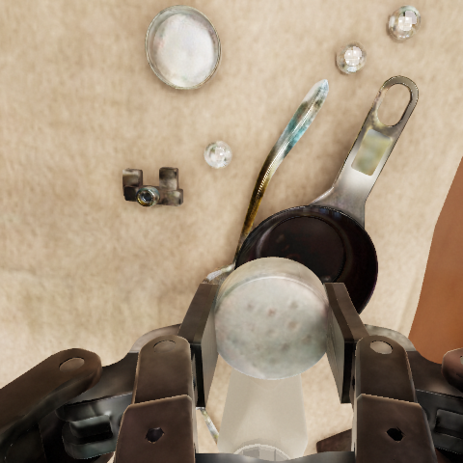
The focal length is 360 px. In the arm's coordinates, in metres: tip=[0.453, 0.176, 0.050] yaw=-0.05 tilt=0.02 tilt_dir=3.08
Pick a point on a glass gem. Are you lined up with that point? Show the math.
Glass gem: at (349, 58)
Spot straight below the gripper: (274, 222)
Offset right in the image ≈ 0.045 m
Offset up in the image ≈ 0.101 m
Image right, in the arm's axes = (cos(yaw), sin(yaw)) = (cos(-0.05), sin(-0.05)) = (0.999, -0.050)
Image up, in the arm's axes = (-sin(yaw), cos(yaw)) = (0.050, 0.999)
Move = offset right * image right + offset up * image up = 0.045 * (0.999, -0.050) + 0.101 * (0.050, 0.999) = (0.050, 0.099) m
Target = tip + move = (0.453, 0.176) + (0.050, 0.099) = (0.503, 0.275) m
Length of the move = sqrt(0.050^2 + 0.099^2) = 0.111 m
Lined up (within 0.02 m)? 0.111 >= 0.02, so no
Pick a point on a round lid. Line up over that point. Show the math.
Round lid: at (177, 64)
Spot straight below the gripper: (274, 222)
Offset right in the image ≈ -0.060 m
Offset up in the image ≈ 0.098 m
Image right, in the arm's axes = (cos(yaw), sin(yaw)) = (cos(-0.05), sin(-0.05)) = (0.999, -0.050)
Image up, in the arm's axes = (-sin(yaw), cos(yaw)) = (0.050, 0.999)
Move = offset right * image right + offset up * image up = -0.060 * (0.999, -0.050) + 0.098 * (0.050, 0.999) = (-0.055, 0.101) m
Target = tip + move = (0.453, 0.176) + (-0.055, 0.101) = (0.398, 0.277) m
Length of the move = sqrt((-0.055)^2 + 0.101^2) = 0.115 m
Lined up before the move (within 0.02 m)? 0.115 >= 0.02, so no
